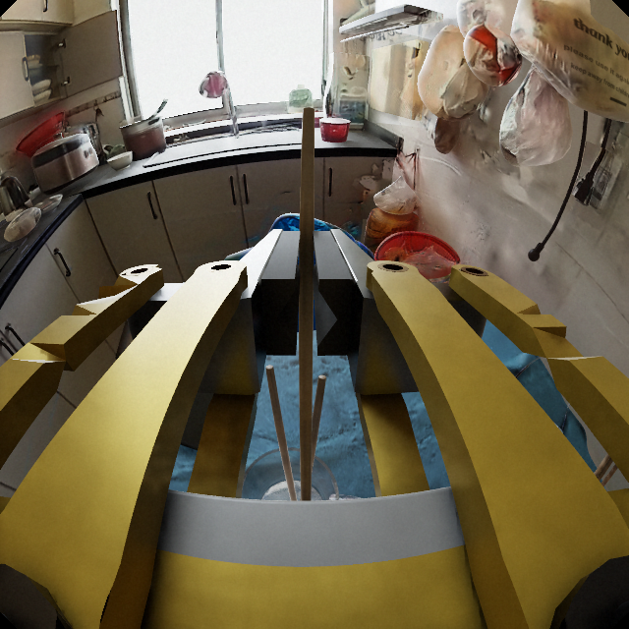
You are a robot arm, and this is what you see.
<question>Find which of the rice cooker at pixel x=72, y=155 and the wooden chopstick at pixel x=309, y=311 lies farther from the camera.</question>
<answer>the rice cooker</answer>
<question>Range to the pot at pixel x=146, y=130?</question>
<answer>1124mm</answer>
<question>From the camera's viewpoint, is pixel x=54, y=175 closer in than pixel x=301, y=596? Return a boolean.</question>
<answer>false</answer>
<question>depth of pixel x=353, y=118</question>
<answer>1336mm</answer>
<question>Guess how far pixel x=408, y=211 is from the lens.</question>
<answer>1022mm</answer>
